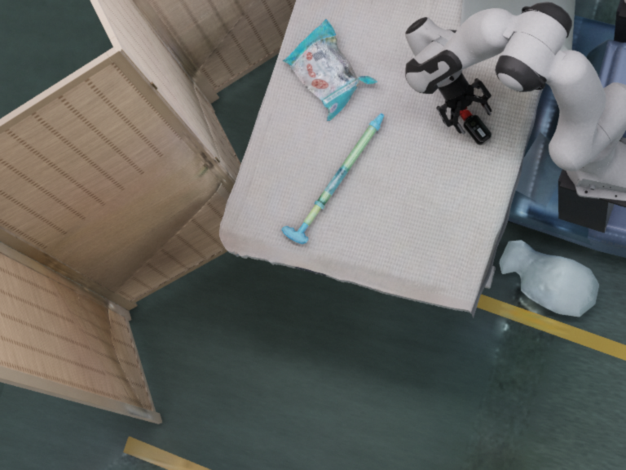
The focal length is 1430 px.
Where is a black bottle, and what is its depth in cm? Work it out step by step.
Location: (475, 133)
Edge pixels: (467, 117), (487, 141)
Apparent span = sqrt((487 - 467)^2 + (141 - 117)^2) = 31 px
Actual span: about 8.6 cm
Depth = focal length * actual span / apparent span = 1430 * 8.6 / 31 = 396.7 cm
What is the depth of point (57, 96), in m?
3.065
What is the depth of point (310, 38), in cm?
396.8
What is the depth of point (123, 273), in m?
4.316
